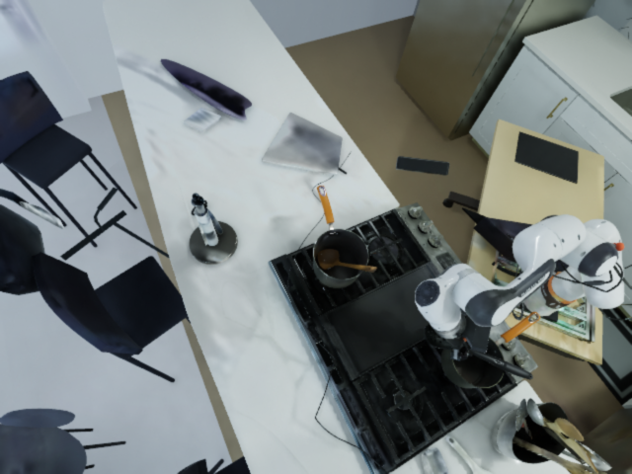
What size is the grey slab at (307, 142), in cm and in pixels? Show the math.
Real size ≈ 29.7 cm
Endpoints: (275, 137), (340, 149)
Size in pixels = √((340 - 275)² + (149 - 137)²) = 66 px
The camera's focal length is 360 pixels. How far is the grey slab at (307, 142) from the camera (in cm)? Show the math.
Distance = focal length · real size / size in pixels = 360 · 29.7 / 66 = 162.0 cm
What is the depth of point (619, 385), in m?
2.149
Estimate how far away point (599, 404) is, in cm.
209.6
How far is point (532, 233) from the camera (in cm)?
93.6
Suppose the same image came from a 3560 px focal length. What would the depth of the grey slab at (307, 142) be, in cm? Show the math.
Distance = focal length · real size / size in pixels = 3560 · 29.7 / 66 = 1602.0 cm
